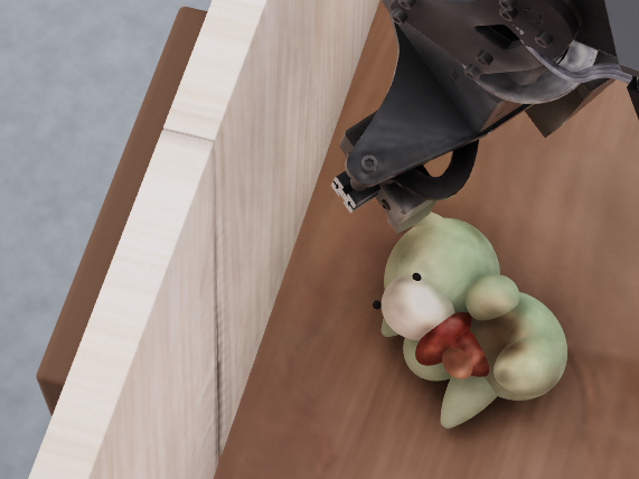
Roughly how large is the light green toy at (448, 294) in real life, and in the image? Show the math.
Real size: about 6.3 cm
Edge pixels: (407, 231), (518, 400)
Size in pixels = sqrt((518 - 407)^2 + (400 - 231)^2) = 202 px
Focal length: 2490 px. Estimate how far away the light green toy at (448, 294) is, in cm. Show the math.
Depth = focal length * real size / size in pixels = 2490 * 6.3 / 202 = 77.7 cm
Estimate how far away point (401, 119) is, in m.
0.701
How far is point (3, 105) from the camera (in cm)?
169.6
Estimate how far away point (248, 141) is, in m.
0.712
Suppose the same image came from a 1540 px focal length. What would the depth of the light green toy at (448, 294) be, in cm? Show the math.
Depth = focal length * real size / size in pixels = 1540 * 6.3 / 202 = 48.0 cm
